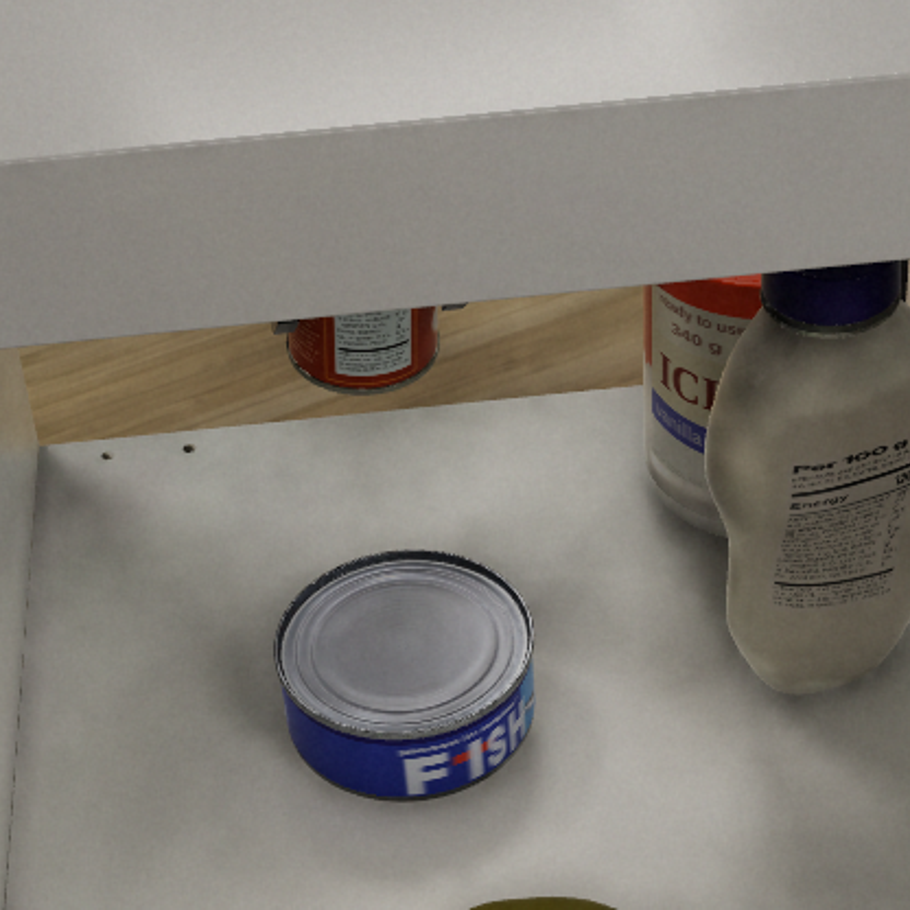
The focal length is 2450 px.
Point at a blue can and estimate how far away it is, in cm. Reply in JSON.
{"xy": [434, 626], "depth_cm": 80.2}
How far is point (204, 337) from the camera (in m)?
1.05
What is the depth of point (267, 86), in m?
0.42
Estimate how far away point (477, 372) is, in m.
1.02
